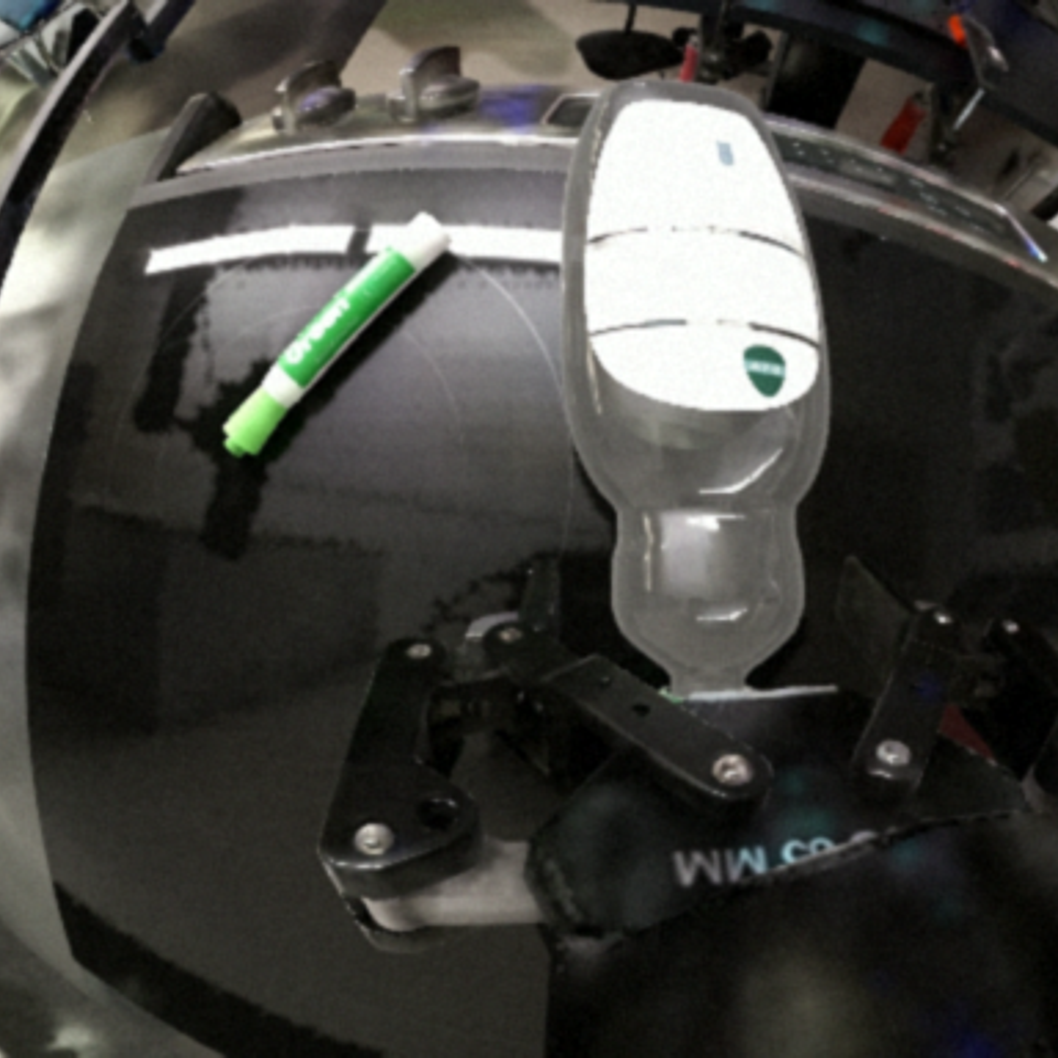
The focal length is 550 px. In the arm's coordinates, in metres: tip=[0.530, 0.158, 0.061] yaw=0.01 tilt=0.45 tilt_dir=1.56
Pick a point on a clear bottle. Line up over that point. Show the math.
Clear bottle: at (681, 183)
Where the gripper would land: (688, 569)
Gap right in the image: about -0.003 m
Gap up in the image: about 0.119 m
Image right, in the arm's axes = (cos(yaw), sin(yaw)) = (cos(0.01), sin(0.01)) = (1.000, 0.010)
Image up, in the arm's axes = (-sin(yaw), cos(yaw)) = (-0.010, 1.000)
Move = gap right * image right + gap up * image up = -0.003 * (1.000, 0.010) + 0.119 * (-0.010, 1.000) = (-0.004, 0.119) m
New position = tip + move = (0.530, 0.158) + (-0.004, 0.119) = (0.526, 0.277) m
Length of the move = sqrt((-0.004)^2 + 0.119^2) = 0.119 m
Lined up before the move (within 0.02 m)? 0.119 >= 0.02, so no
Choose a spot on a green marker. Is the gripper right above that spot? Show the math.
Green marker: at (398, 257)
Where the gripper would land: (688, 569)
Gap right in the image: about -0.106 m
Gap up in the image: about 0.119 m
Image right, in the arm's axes = (cos(yaw), sin(yaw)) = (cos(0.01), sin(0.01)) = (1.000, 0.010)
Image up, in the arm's axes = (-sin(yaw), cos(yaw)) = (-0.010, 1.000)
Move = gap right * image right + gap up * image up = -0.106 * (1.000, 0.010) + 0.119 * (-0.010, 1.000) = (-0.107, 0.118) m
New position = tip + move = (0.530, 0.158) + (-0.107, 0.118) = (0.423, 0.276) m
Length of the move = sqrt((-0.107)^2 + 0.118^2) = 0.159 m
Lined up (within 0.02 m)? 0.159 >= 0.02, so no
